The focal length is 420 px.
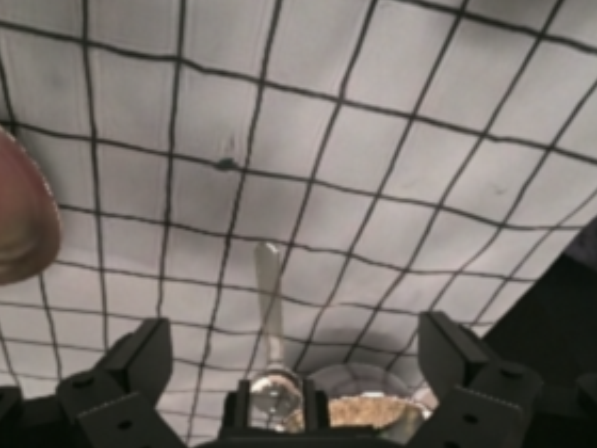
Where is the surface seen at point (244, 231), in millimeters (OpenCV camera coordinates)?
(-33, 5, 247)

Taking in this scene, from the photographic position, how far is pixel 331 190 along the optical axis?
23.4 cm

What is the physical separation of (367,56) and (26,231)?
0.700 ft

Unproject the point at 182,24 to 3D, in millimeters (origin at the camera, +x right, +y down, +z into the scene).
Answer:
(-50, -84, 175)

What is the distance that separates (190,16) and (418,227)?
166mm

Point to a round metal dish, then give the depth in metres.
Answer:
(13, 182), 0.217 metres

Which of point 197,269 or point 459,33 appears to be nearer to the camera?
point 459,33

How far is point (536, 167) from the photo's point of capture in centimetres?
22.7

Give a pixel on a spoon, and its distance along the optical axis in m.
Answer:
[282,387], 0.238 m

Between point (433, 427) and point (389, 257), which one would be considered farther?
point (389, 257)

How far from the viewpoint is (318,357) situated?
0.335 metres

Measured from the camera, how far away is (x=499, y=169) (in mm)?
228

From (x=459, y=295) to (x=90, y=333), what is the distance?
27.2cm

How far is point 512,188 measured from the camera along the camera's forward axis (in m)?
0.234

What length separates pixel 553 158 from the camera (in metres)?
0.224

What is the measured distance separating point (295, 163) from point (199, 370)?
0.207 m

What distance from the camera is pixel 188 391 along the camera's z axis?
0.363 metres

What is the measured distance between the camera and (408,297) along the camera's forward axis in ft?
0.961

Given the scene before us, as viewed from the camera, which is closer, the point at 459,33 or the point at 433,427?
the point at 433,427
